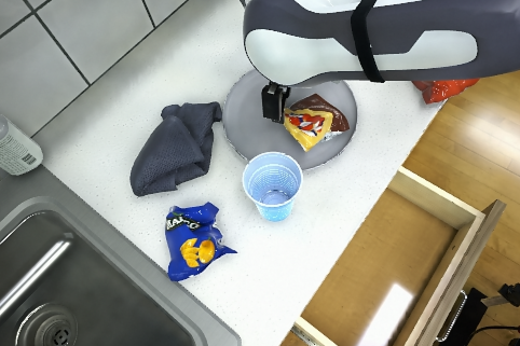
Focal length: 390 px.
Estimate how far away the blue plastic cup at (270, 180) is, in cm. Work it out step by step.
Actual size ≈ 10.2 cm
Edges: (258, 210), (283, 153)
Size in pixels = √((283 − 258)² + (210 − 153)²) = 62 px
Depth = focal length × actual size ÷ size in pixels = 390 × 10.2 ÷ 62 = 64.2 cm
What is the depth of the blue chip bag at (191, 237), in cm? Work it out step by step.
Actual size ≈ 10.7 cm
Edges: (178, 207), (205, 269)
Size in pixels = √((205 − 178)² + (269 − 207)²) = 68 px
Depth = focal length × actual size ÷ size in pixels = 390 × 10.7 ÷ 68 = 61.4 cm
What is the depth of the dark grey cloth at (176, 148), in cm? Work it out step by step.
Actual size ≈ 12.0 cm
Edges: (146, 141), (211, 157)
Size in pixels = √((211 − 146)² + (157 − 141)²) = 67 px
Depth = focal length × actual size ÷ size in pixels = 390 × 12.0 ÷ 67 = 69.9 cm
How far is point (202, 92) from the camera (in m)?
0.81
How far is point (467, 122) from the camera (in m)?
1.72
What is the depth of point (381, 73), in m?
0.31
